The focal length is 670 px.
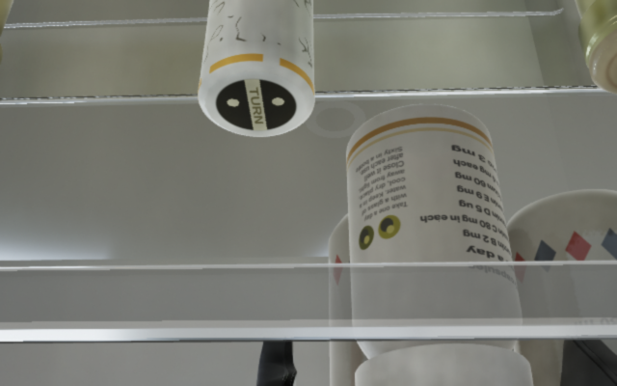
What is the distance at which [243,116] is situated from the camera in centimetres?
16.8

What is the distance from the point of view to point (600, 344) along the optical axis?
0.496 feet

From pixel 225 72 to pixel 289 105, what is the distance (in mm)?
19

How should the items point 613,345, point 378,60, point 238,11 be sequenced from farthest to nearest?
point 378,60, point 613,345, point 238,11

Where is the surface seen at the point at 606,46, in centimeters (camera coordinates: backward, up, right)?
(-16.1, 3.5, 7.2)

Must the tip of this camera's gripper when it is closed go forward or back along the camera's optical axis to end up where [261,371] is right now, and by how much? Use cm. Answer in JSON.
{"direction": "back", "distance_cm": 2.7}

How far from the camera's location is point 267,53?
6.09 inches

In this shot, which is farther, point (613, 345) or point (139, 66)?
point (139, 66)

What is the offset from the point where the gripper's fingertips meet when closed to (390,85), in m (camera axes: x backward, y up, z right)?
(-0.175, 0.097, 0.014)

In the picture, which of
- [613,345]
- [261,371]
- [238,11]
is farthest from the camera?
[613,345]

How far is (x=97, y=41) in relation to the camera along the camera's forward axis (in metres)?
0.366

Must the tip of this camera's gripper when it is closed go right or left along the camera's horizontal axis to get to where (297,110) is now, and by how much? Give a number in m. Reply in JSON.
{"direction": "left", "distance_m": 0.031}

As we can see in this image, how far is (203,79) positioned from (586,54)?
97mm

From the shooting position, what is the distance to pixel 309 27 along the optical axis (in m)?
0.171

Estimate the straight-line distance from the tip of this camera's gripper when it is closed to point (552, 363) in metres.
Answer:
0.063

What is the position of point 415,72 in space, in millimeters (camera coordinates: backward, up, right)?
(-345, 62, 55)

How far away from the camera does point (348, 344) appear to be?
214 millimetres

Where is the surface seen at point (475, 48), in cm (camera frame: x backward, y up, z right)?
(-35.2, 7.6, 8.8)

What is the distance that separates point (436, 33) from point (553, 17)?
6.2cm

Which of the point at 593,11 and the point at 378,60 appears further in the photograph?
the point at 378,60

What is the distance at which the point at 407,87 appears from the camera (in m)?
0.340

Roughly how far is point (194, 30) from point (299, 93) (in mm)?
226

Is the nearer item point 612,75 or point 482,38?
point 612,75

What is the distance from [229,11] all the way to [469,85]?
0.203m

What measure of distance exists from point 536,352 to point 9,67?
0.983ft

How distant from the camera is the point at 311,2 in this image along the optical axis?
179mm

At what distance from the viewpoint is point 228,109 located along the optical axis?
166mm
